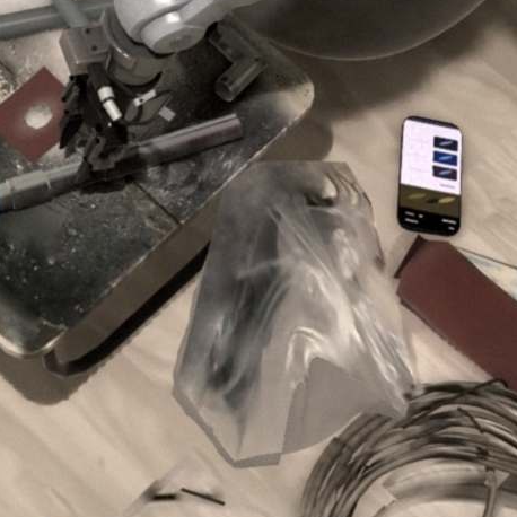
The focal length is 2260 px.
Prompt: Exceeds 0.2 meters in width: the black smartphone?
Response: No.

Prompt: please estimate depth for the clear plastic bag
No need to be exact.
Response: 2.5 meters.

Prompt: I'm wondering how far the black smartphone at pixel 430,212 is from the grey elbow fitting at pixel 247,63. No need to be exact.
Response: 0.4 meters.

